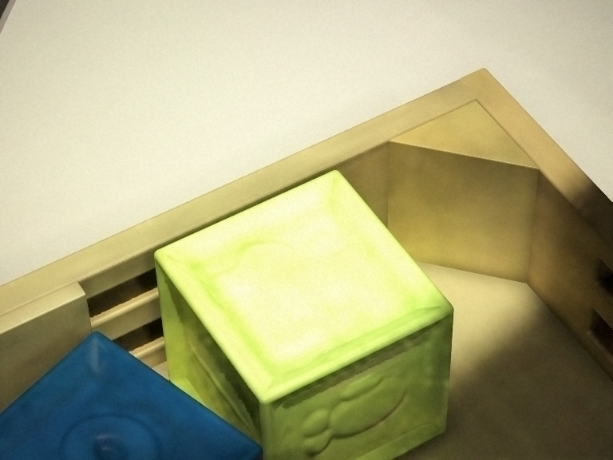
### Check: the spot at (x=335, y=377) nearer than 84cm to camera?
yes

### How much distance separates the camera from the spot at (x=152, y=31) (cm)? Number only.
61.0

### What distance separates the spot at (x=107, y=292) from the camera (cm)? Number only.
49.7

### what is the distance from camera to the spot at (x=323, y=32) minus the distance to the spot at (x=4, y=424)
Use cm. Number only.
16.8

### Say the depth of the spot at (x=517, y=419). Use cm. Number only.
50.4

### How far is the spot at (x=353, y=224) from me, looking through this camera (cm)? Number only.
48.2

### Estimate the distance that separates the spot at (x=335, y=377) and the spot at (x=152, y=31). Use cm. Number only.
19.0

